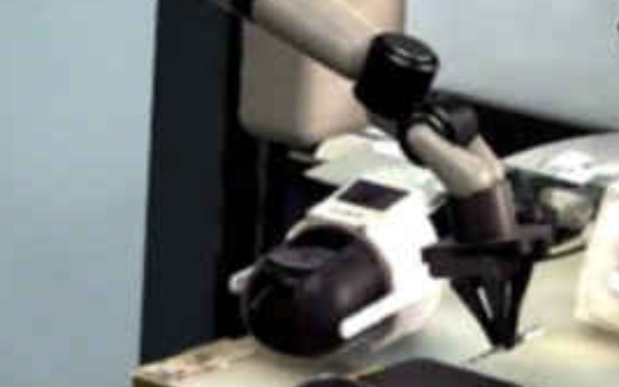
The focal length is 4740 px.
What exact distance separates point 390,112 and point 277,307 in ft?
0.717

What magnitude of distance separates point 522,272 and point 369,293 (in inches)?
6.70

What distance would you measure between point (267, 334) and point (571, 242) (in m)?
0.557

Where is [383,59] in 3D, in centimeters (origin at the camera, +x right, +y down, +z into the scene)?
(6.4, -11.7, 412.1)

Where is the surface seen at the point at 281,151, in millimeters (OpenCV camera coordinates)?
(-28, -43, 4844)

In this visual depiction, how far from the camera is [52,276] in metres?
6.040

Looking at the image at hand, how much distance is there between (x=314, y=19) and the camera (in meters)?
4.169

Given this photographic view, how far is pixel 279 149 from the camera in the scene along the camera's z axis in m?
4.844

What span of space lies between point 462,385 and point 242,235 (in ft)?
2.114

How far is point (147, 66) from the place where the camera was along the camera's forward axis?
231.32 inches

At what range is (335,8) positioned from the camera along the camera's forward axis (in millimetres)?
4174

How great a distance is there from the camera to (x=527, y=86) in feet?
18.068

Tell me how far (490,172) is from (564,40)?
135.4 centimetres

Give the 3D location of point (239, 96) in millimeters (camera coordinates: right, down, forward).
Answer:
(-70, -98, 4775)

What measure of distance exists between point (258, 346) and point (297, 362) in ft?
0.182

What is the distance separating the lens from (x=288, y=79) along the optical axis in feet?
15.337

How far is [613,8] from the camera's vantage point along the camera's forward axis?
17.749 feet

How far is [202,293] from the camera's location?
4.840 metres
